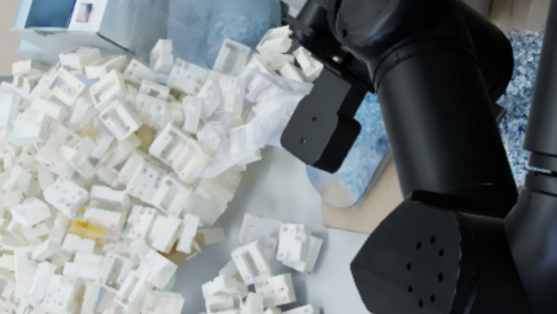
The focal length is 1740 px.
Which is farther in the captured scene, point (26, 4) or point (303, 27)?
point (26, 4)

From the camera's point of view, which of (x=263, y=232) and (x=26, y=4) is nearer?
(x=263, y=232)

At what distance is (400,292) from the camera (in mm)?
1072

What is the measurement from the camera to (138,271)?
1655mm

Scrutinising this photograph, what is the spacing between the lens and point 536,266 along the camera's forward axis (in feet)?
3.347

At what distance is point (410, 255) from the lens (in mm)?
1066

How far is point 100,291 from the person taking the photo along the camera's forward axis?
1712 mm

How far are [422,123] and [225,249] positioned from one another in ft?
1.935

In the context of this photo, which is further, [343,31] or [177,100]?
[177,100]

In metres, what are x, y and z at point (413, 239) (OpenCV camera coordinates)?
(0.082, 0.050, 1.067)

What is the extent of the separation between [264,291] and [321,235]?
0.076m

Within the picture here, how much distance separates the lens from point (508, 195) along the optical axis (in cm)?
112.8

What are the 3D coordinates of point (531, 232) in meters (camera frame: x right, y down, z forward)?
(0.147, 0.044, 1.019)

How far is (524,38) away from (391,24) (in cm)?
39.8

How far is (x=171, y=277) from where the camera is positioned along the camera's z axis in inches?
66.63

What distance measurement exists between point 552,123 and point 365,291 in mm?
180

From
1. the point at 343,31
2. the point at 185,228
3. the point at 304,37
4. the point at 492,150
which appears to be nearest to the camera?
the point at 492,150

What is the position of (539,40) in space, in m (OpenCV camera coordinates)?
(0.232, -0.104, 1.562)

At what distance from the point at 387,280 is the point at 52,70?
828 millimetres

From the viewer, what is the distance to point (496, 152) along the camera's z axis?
1.156 meters

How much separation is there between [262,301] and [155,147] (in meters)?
0.189

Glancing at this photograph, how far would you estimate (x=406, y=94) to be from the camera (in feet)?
3.891

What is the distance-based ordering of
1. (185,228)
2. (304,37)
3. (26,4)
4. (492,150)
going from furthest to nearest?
(26,4) → (185,228) → (304,37) → (492,150)
